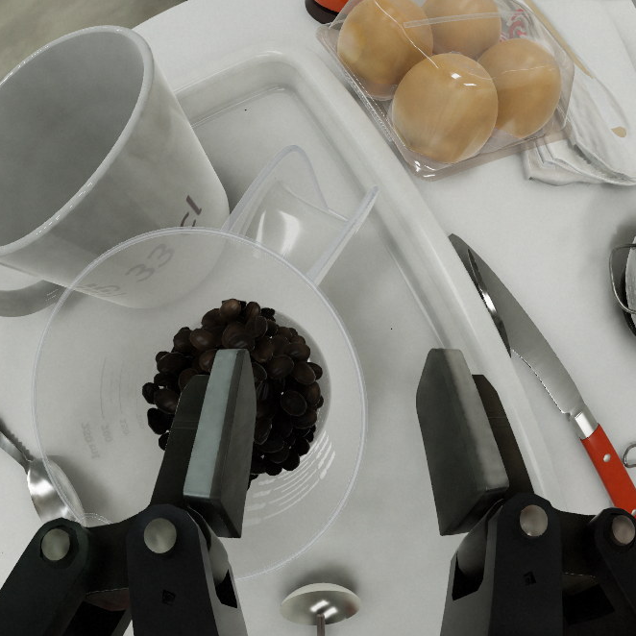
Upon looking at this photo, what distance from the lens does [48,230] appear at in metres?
0.069

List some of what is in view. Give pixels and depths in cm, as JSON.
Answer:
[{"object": "small steel ladle", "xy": [312, 604], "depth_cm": 14.3}, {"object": "white mug", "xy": [126, 147], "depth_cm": 7.3}]

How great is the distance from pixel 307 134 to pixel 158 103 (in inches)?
4.24

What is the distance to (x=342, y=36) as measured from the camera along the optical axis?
0.456ft

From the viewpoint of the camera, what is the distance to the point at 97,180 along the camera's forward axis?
0.070 metres

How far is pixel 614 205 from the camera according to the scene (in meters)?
0.175

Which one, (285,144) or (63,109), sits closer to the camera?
(63,109)

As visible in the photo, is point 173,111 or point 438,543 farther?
point 438,543

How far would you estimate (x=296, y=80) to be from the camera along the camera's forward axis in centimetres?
16.6

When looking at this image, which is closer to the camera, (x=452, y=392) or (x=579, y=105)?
(x=452, y=392)

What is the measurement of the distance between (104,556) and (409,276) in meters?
0.152

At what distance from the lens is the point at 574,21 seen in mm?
165

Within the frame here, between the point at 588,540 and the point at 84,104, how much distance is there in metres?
0.199

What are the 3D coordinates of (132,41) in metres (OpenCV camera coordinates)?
(-0.054, -0.081, 0.078)

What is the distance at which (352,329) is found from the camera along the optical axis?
161mm

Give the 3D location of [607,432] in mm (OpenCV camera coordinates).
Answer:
(164, 63, 158)

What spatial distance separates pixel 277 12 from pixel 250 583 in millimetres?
342

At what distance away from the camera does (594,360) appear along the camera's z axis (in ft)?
0.535
